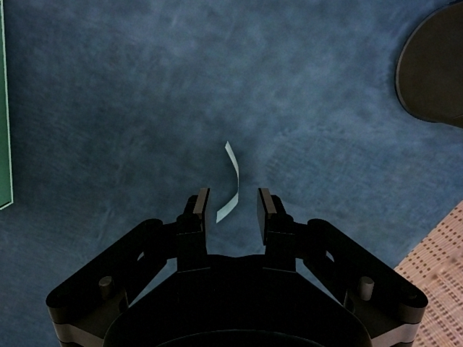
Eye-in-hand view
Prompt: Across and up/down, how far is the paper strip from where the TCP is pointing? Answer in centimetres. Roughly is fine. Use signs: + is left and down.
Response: [1, 3]

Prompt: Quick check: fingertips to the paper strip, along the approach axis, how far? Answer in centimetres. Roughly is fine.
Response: 4

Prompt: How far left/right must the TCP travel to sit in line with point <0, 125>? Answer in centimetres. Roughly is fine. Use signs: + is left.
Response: 18

